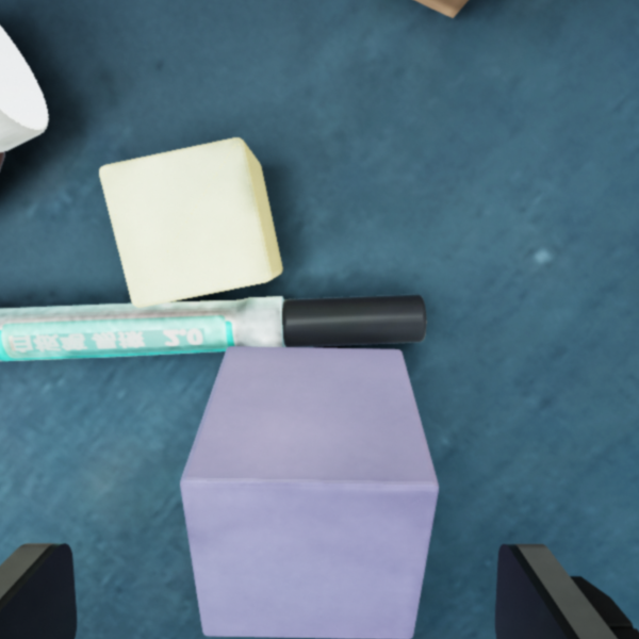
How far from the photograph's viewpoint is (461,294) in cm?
15.2

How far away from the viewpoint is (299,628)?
112mm

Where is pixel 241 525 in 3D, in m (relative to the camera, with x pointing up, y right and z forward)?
(-0.041, -0.016, 0.097)

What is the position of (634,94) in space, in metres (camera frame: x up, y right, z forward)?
(0.067, 0.094, 0.143)

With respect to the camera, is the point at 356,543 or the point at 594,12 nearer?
the point at 356,543

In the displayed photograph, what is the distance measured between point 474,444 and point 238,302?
0.09 m

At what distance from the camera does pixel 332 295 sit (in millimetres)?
152

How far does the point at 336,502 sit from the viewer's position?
0.09 m

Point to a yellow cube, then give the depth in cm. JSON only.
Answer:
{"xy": [214, 199], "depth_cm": 11.4}

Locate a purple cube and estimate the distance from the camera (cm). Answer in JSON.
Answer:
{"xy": [334, 453], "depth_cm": 9.9}

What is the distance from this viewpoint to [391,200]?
147mm

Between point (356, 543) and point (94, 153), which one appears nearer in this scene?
point (356, 543)

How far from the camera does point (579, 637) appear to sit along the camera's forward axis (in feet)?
0.21

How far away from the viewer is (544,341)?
154 millimetres

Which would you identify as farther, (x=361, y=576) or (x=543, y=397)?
(x=543, y=397)

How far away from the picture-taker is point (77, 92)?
5.64 inches

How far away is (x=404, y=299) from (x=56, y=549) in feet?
0.33

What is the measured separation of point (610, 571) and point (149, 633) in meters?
0.16

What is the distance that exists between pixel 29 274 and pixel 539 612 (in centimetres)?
15.8
